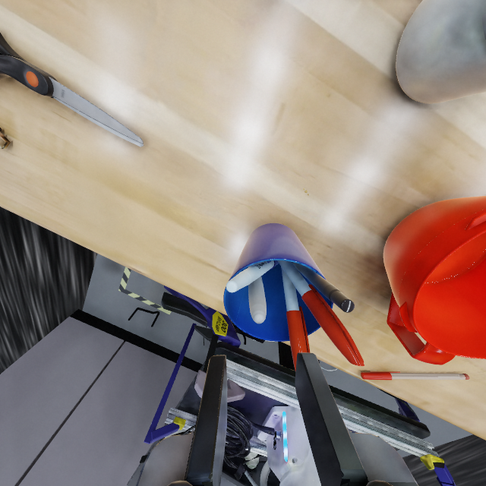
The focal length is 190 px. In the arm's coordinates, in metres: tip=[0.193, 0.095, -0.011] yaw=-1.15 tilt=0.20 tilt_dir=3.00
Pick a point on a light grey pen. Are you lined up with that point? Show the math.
Light grey pen: pixel (257, 285)
Where the gripper would land: (263, 315)
Error right in the picture ≈ -0.004 m
Error up in the picture ≈ 0.003 m
Picture right, in the arm's axes = (cos(yaw), sin(yaw)) = (cos(-1.15), sin(-1.15)) = (0.408, -0.913)
Picture up, in the arm's axes = (-sin(yaw), cos(yaw)) = (0.913, 0.408)
Move = error right * picture right + error up * picture up = -0.004 * (0.408, -0.913) + 0.003 * (0.913, 0.408) = (0.001, 0.005) m
Goal = tip + move = (0.193, 0.095) + (0.001, 0.005) = (0.194, 0.100) m
Distance to move = sqrt(0.001^2 + 0.005^2) = 0.005 m
Lined up (within 0.02 m)? 0.005 < 0.02, so yes
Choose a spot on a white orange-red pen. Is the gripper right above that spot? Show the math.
White orange-red pen: pixel (304, 288)
Where the gripper would land: (263, 315)
Error right in the picture ≈ 0.033 m
Error up in the picture ≈ -0.012 m, after correcting for the viewing angle (in raw pixels, the point is above the landing spot)
Picture right, in the arm's axes = (cos(yaw), sin(yaw)) = (cos(-1.15), sin(-1.15)) = (0.408, -0.913)
Picture up, in the arm's axes = (-sin(yaw), cos(yaw)) = (0.913, 0.408)
Move = error right * picture right + error up * picture up = 0.033 * (0.408, -0.913) + (-0.012) * (0.913, 0.408) = (0.003, -0.035) m
Goal = tip + move = (0.193, 0.095) + (0.003, -0.035) = (0.196, 0.060) m
Distance to move = sqrt(0.003^2 + (-0.035)^2) = 0.035 m
Lined up (within 0.02 m)? 0.035 >= 0.02, so no
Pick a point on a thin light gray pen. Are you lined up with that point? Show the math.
Thin light gray pen: pixel (244, 275)
Where the gripper would land: (263, 315)
Error right in the picture ≈ -0.011 m
Error up in the picture ≈ 0.019 m
Picture right, in the arm's axes = (cos(yaw), sin(yaw)) = (cos(-1.15), sin(-1.15)) = (0.408, -0.913)
Picture up, in the arm's axes = (-sin(yaw), cos(yaw)) = (0.913, 0.408)
Move = error right * picture right + error up * picture up = -0.011 * (0.408, -0.913) + 0.019 * (0.913, 0.408) = (0.013, 0.018) m
Goal = tip + move = (0.193, 0.095) + (0.013, 0.018) = (0.206, 0.113) m
Distance to move = sqrt(0.013^2 + 0.018^2) = 0.022 m
Lined up (within 0.02 m)? 0.022 >= 0.02, so no
